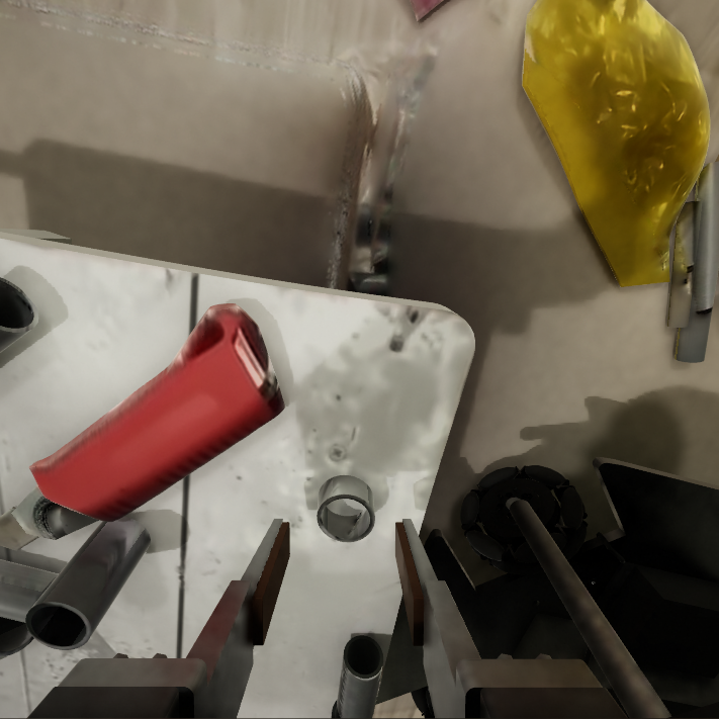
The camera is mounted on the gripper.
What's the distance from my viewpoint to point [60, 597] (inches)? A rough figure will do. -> ~5 in
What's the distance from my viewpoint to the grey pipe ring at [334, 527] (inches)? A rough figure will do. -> ~7 in
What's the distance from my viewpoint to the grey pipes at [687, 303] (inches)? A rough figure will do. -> ~17 in
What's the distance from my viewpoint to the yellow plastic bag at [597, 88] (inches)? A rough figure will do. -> ~13 in
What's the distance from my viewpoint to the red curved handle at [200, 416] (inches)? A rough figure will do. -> ~6 in
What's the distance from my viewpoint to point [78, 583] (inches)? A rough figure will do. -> ~6 in
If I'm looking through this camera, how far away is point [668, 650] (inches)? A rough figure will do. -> ~14 in
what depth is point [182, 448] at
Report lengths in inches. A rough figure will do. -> ~6 in
